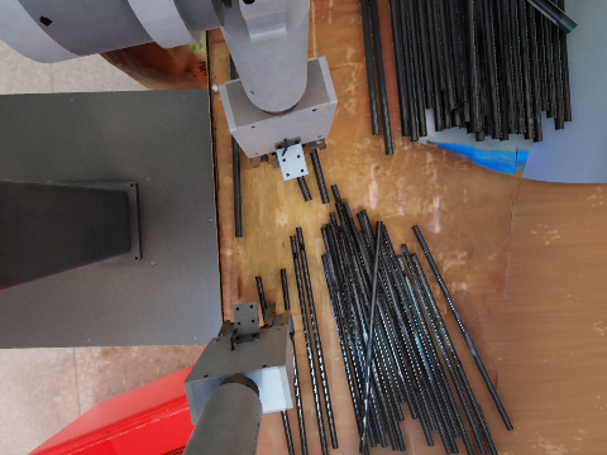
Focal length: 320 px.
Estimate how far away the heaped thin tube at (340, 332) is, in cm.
50.3
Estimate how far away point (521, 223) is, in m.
0.486
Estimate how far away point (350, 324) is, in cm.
48.9
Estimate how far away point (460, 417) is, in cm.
50.0
